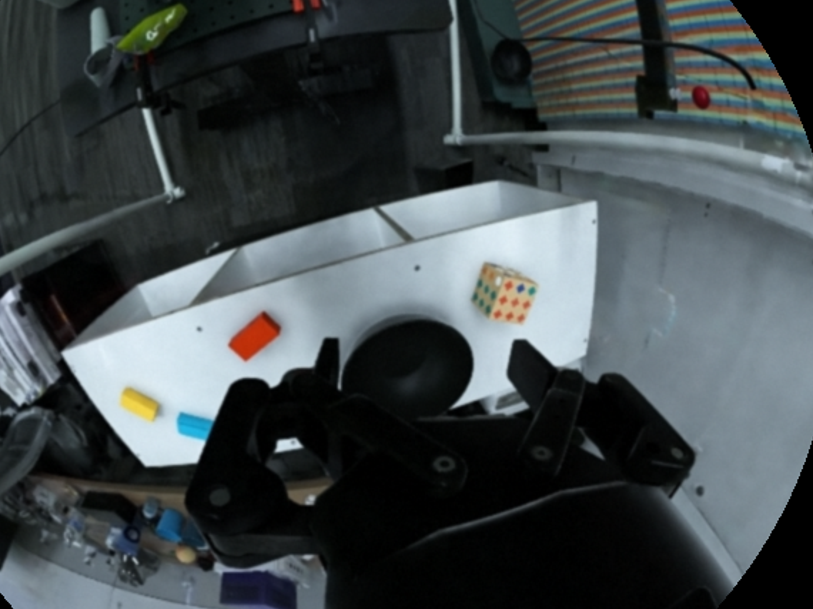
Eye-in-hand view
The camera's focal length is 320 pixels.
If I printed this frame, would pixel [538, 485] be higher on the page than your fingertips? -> No.
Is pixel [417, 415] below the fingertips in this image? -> Yes.
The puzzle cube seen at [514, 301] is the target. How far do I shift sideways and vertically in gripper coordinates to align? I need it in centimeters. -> You'd move 15.1 cm to the right and 4.0 cm down.
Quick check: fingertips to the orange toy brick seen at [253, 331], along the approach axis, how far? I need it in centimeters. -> 20.0 cm in the pointing direction.
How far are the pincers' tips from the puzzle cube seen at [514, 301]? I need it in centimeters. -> It's 25.6 cm.
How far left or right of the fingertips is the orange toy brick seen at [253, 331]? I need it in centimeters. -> Approximately 17.0 cm to the left.
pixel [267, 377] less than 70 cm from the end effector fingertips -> yes
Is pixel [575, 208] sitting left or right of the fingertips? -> For pixel [575, 208], it's right.
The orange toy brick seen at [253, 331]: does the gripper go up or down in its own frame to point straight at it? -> You'd move down.
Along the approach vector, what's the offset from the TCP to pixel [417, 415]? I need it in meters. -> Close to 0.217 m.
